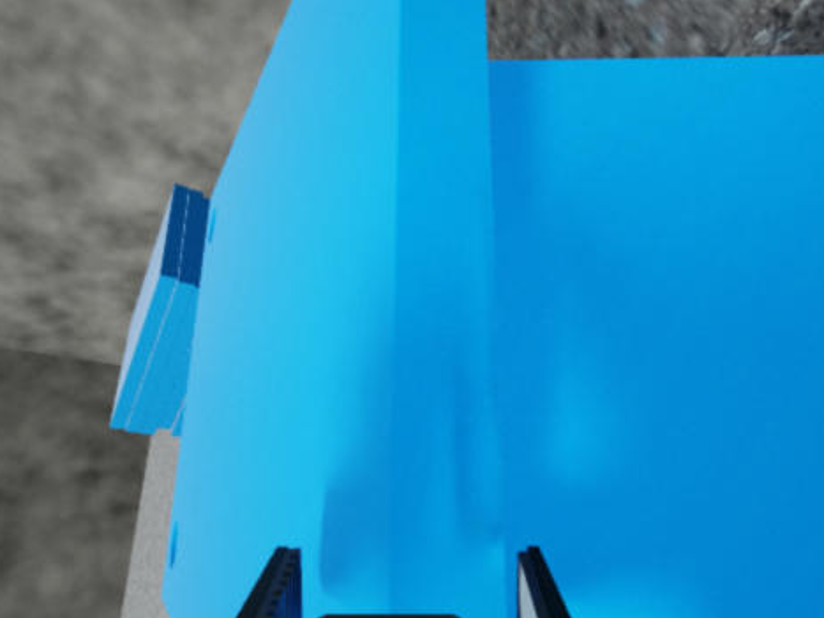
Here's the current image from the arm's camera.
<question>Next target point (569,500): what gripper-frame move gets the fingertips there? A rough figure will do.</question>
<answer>5 cm to the right, 2 cm up, 1 cm forward</answer>
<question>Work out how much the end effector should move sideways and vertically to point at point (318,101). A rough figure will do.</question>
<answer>5 cm to the left, 17 cm up</answer>
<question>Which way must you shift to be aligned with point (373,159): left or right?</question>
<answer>Left</answer>
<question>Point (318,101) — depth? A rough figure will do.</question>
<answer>26 cm</answer>
